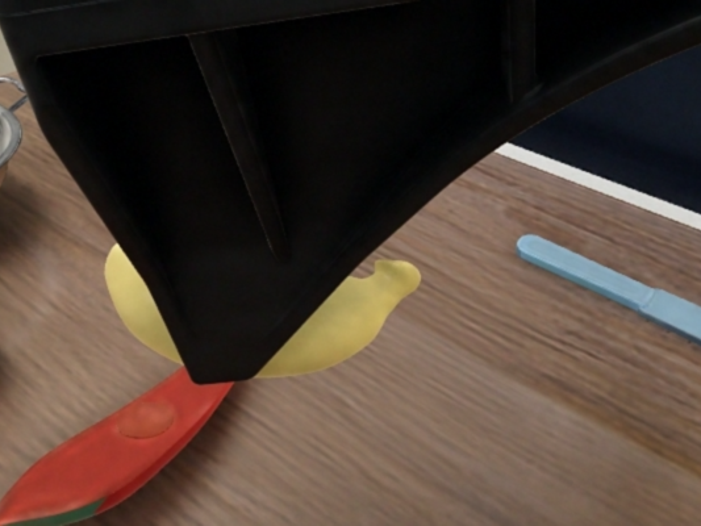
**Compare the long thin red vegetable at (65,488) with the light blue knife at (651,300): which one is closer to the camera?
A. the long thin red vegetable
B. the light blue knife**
A. the long thin red vegetable

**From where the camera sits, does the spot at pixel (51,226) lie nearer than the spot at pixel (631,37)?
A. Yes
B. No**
B. No

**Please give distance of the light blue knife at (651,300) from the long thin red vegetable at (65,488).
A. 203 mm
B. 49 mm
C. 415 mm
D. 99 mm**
A. 203 mm

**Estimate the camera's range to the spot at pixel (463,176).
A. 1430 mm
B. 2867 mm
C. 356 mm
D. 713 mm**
C. 356 mm

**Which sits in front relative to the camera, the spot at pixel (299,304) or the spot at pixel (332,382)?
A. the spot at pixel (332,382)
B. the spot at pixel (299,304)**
B. the spot at pixel (299,304)

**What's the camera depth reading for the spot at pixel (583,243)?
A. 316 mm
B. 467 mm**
A. 316 mm

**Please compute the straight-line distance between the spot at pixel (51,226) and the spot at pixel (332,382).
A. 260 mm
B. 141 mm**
B. 141 mm

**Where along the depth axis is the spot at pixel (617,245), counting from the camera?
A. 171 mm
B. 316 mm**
B. 316 mm

